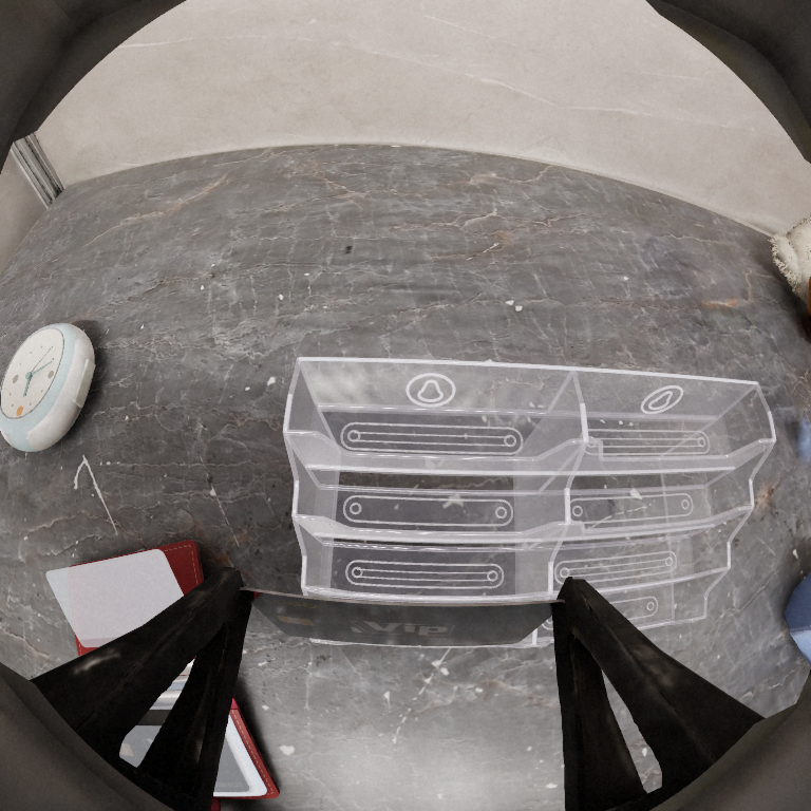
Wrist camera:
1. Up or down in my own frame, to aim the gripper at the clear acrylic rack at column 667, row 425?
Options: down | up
up
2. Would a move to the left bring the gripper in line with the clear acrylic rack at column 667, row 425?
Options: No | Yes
No
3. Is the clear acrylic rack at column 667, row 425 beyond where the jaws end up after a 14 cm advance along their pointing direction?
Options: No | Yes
No
